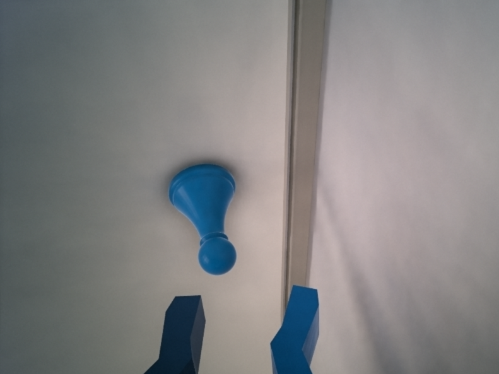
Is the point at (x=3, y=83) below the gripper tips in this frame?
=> No
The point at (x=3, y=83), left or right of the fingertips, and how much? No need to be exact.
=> Left: 5 cm
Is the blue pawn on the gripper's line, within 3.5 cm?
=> Yes
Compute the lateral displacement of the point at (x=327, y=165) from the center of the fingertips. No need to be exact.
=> Right: 1 cm
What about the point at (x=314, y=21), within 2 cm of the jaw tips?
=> No
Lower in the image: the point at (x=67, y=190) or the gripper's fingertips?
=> The gripper's fingertips
